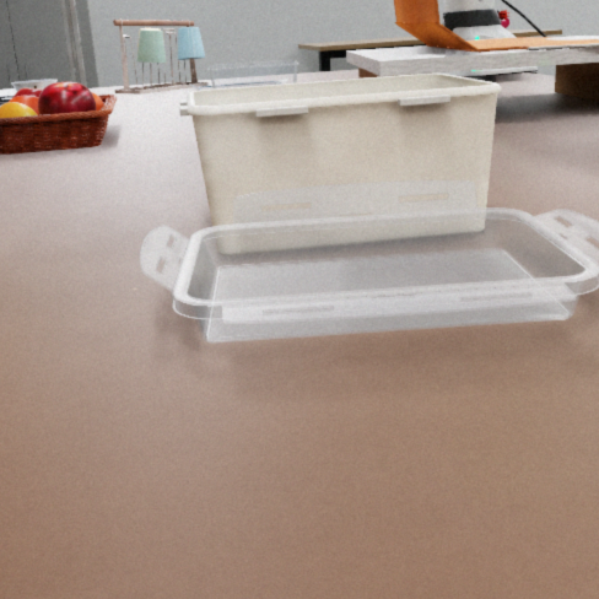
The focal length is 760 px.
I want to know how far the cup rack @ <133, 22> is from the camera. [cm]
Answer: 195.1 centimeters.
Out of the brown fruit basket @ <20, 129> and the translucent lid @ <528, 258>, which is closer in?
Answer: The translucent lid.
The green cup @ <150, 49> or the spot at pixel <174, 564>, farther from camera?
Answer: The green cup @ <150, 49>.
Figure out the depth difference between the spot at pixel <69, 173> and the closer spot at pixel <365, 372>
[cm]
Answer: 54.1 centimeters.
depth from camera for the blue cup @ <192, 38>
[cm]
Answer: 199.2 centimeters.
